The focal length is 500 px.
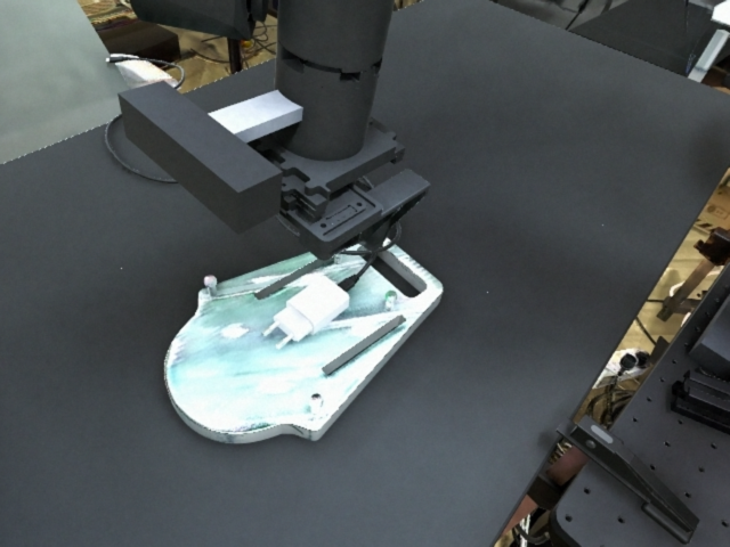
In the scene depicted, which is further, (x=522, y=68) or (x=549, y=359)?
(x=522, y=68)

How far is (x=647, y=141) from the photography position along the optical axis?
807 millimetres

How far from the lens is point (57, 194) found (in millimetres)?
601

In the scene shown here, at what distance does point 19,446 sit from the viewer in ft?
1.330

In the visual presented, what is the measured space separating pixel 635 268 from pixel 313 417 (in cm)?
43.5

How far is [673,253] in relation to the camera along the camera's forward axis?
0.635 metres

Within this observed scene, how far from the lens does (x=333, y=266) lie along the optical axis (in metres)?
0.537

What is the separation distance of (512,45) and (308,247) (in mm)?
904

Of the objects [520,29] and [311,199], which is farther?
[520,29]

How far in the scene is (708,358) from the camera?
1.601ft

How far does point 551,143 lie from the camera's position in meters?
0.778

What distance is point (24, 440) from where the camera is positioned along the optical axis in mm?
409

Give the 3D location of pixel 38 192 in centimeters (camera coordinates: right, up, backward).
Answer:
(-38.9, 9.7, -60.0)

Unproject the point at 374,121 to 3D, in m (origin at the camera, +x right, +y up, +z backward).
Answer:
(0.007, 0.102, -0.339)

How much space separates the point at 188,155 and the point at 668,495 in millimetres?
412

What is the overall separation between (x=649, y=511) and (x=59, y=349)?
52.0 cm

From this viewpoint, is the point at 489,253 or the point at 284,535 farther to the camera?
the point at 489,253

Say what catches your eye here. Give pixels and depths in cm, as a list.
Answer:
- white charger (326, 303): 47.5 cm
- black charging cable (350, 284): 51.0 cm
